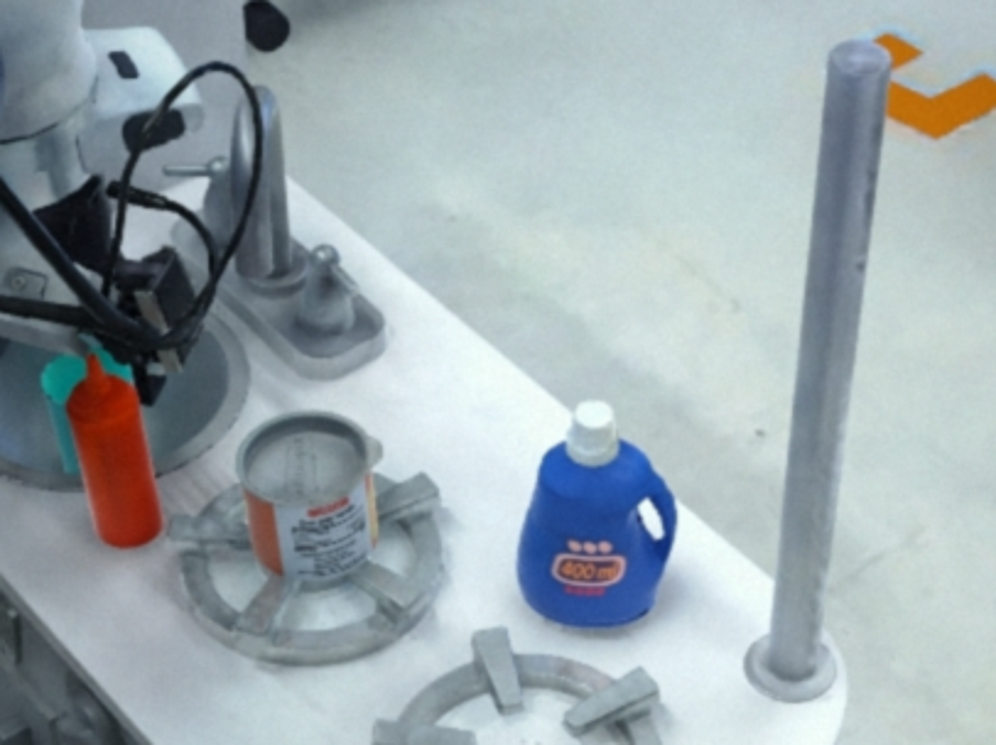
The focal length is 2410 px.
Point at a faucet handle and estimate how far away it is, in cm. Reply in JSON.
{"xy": [334, 300], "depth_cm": 131.7}
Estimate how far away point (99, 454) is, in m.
1.182
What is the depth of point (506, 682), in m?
1.135
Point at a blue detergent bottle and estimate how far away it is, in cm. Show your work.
Location: (597, 523)
Edge pixels: (525, 513), (669, 554)
Apparent size = √((669 − 525)² + (554 − 513)²) = 150 px
Physical size ≈ 7.4 cm
Depth = focal length × physical size ÷ apparent size = 2410 × 7.4 ÷ 150 = 118.9 cm
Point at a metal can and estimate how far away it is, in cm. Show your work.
Location: (334, 540)
Edge pixels: (250, 538), (377, 521)
Apparent size = √((377 − 250)² + (538 − 521)²) = 128 px
Physical size ≈ 6.3 cm
Depth = focal length × physical size ÷ apparent size = 2410 × 6.3 ÷ 128 = 118.6 cm
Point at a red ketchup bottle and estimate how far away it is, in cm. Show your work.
Location: (118, 520)
Edge pixels: (85, 487), (153, 470)
Apparent size = √((153 − 85)² + (487 − 470)²) = 70 px
Physical size ≈ 3.4 cm
Depth = focal length × physical size ÷ apparent size = 2410 × 3.4 ÷ 70 = 117.1 cm
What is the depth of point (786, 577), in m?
1.125
